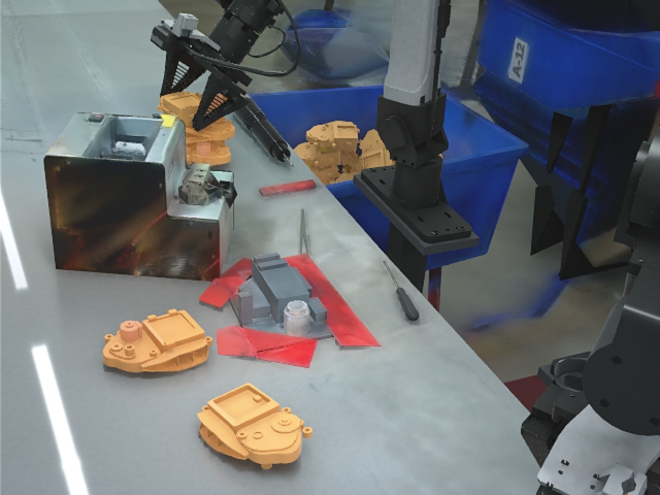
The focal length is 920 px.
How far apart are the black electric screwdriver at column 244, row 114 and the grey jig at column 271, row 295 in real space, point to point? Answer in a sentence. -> Between the black electric screwdriver at column 244, row 114 and the grey jig at column 271, row 295, the distance is 50.1 cm.
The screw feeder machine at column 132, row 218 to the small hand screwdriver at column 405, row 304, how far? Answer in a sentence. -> Between the screw feeder machine at column 132, row 218 and the small hand screwdriver at column 405, row 304, the distance is 31.4 cm.
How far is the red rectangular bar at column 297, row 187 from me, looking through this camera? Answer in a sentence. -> The red rectangular bar at column 297, row 187 lies at roughly 124.7 cm from the camera.
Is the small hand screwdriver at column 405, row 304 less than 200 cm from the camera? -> yes
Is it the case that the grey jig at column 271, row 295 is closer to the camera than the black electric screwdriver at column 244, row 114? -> yes
